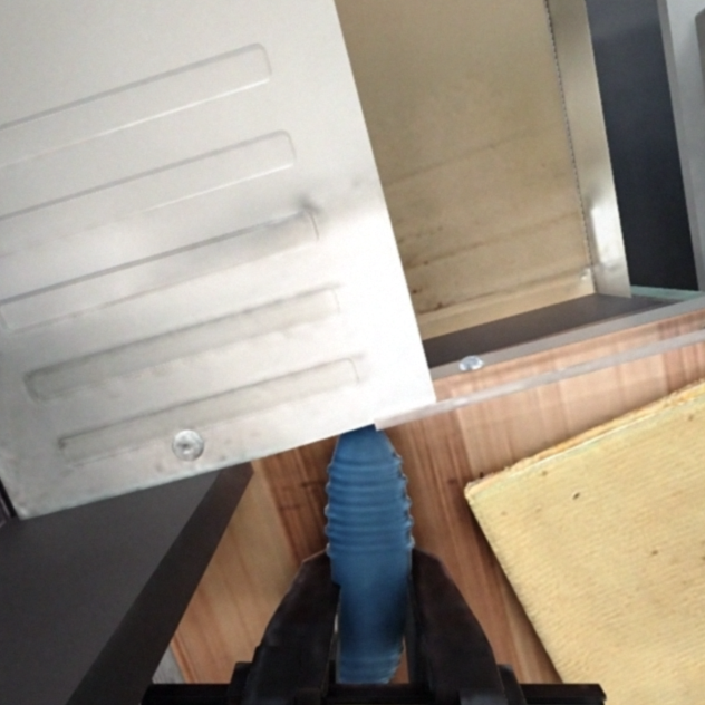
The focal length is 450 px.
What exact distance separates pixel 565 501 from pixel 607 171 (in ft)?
0.47

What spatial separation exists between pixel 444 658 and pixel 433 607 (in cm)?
1.5

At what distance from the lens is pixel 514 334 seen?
6.65 inches

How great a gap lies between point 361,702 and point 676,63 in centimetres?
54.6

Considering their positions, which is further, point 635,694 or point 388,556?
point 635,694

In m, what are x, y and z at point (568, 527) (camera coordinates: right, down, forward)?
(0.063, 0.051, 0.130)

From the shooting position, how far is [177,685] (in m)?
0.10

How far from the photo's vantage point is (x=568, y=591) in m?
0.13

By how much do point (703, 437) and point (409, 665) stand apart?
10.0 cm

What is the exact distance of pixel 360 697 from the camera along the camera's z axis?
0.09 meters

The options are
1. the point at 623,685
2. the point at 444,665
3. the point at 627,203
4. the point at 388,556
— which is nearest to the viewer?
the point at 444,665

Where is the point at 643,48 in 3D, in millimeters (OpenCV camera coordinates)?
(373, -390, 572)

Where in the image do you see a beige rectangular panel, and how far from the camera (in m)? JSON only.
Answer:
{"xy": [600, 229], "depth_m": 0.193}

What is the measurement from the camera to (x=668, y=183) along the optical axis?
23.77 inches

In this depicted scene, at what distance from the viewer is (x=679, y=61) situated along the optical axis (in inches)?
16.02

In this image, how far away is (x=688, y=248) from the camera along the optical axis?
2.034ft

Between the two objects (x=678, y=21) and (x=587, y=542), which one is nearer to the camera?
(x=587, y=542)

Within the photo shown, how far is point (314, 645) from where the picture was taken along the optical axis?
3.86 inches
